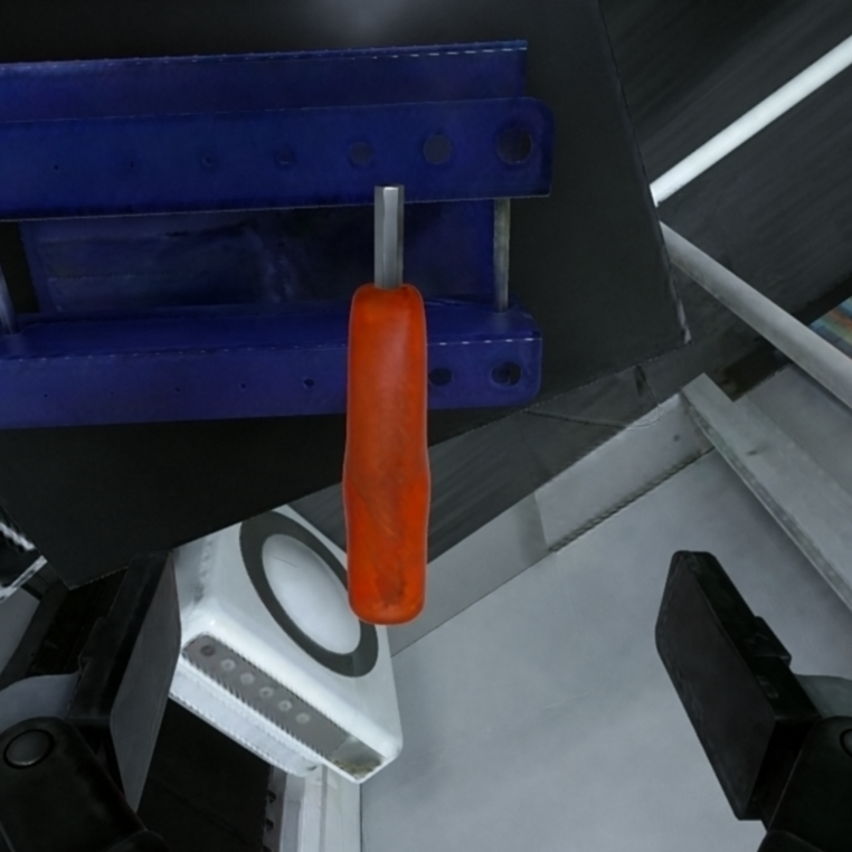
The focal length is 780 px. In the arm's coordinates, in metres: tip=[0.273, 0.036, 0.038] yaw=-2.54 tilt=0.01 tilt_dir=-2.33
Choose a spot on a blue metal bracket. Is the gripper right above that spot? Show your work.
Blue metal bracket: at (149, 294)
Spot straight below the gripper: (409, 503)
Offset right in the picture ≈ -0.095 m
Offset up in the picture ≈ -0.011 m (measured in the arm's xy plane; from this camera angle, the point appears above the landing spot)
Picture right, in the arm's axes = (cos(yaw), sin(yaw)) = (cos(-2.54), sin(-2.54)) = (-0.824, -0.566)
Picture up, in the arm's axes = (-sin(yaw), cos(yaw)) = (0.566, -0.824)
Move = offset right × picture right + offset up × picture up = -0.095 × (-0.824, -0.566) + (-0.011) × (0.566, -0.824) = (0.072, 0.063) m
Goal = tip + move = (0.273, 0.036) + (0.072, 0.063) = (0.345, 0.099) m
Distance to move = √(0.072² + 0.063²) = 0.096 m
Lined up (within 0.02 m)? 0.096 ≥ 0.02, so no
